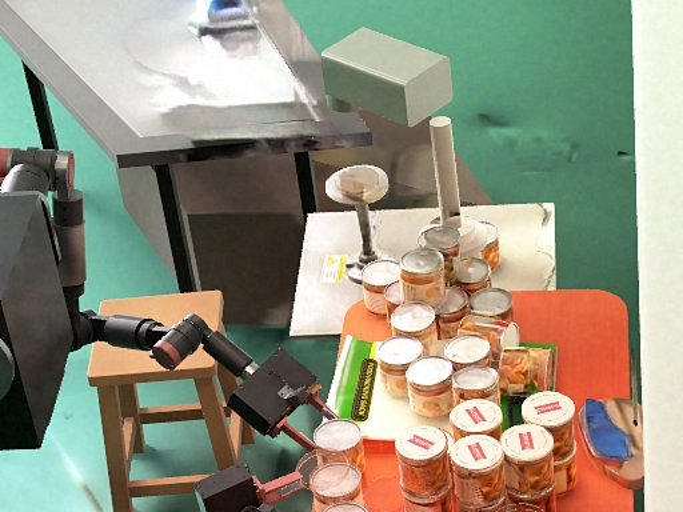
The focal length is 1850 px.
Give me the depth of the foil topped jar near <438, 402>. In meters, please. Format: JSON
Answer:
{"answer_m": 3.27}
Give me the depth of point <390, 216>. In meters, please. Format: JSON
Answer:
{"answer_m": 4.11}
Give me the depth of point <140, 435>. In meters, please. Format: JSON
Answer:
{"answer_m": 4.44}
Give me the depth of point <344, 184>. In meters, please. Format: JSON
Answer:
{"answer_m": 3.81}
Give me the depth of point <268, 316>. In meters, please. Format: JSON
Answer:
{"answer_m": 4.82}
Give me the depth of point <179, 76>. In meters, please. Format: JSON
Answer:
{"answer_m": 4.64}
